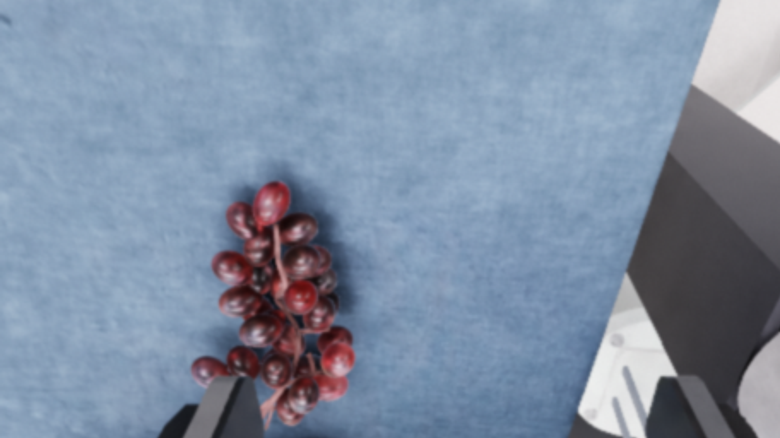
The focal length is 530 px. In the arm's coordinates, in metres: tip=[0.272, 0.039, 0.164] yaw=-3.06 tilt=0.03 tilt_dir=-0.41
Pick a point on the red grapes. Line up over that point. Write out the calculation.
Red grapes: pixel (307, 295)
Where the gripper would land: (455, 126)
Error right in the picture ≈ -0.076 m
Error up in the picture ≈ -0.078 m
Picture right, in the arm's axes = (cos(yaw), sin(yaw)) = (cos(-3.06), sin(-3.06)) = (-0.997, -0.082)
Picture up, in the arm's axes = (-sin(yaw), cos(yaw)) = (0.082, -0.997)
Move = error right · picture right + error up · picture up = -0.076 · (-0.997, -0.082) + (-0.078) · (0.082, -0.997) = (0.069, 0.084) m
New position = tip + move = (0.272, 0.039) + (0.069, 0.084) = (0.341, 0.123) m
Length of the move = √(0.069² + 0.084²) = 0.109 m
Lined up already (within 0.02 m)? 0.109 ≥ 0.02, so no
